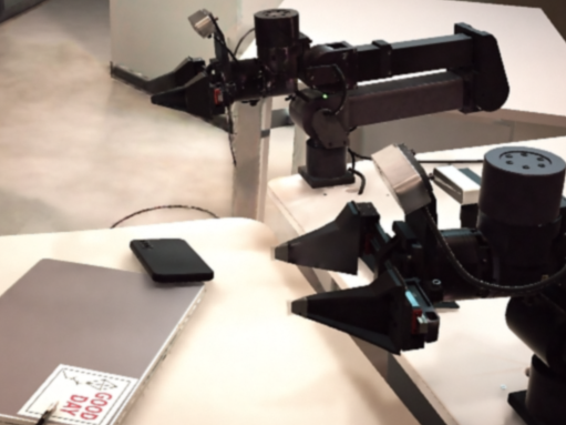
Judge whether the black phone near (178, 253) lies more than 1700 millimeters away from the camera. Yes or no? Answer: No
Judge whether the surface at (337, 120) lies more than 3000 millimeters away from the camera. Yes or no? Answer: No
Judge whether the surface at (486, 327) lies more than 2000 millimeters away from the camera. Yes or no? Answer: No
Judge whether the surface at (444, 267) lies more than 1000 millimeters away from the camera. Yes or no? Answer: No
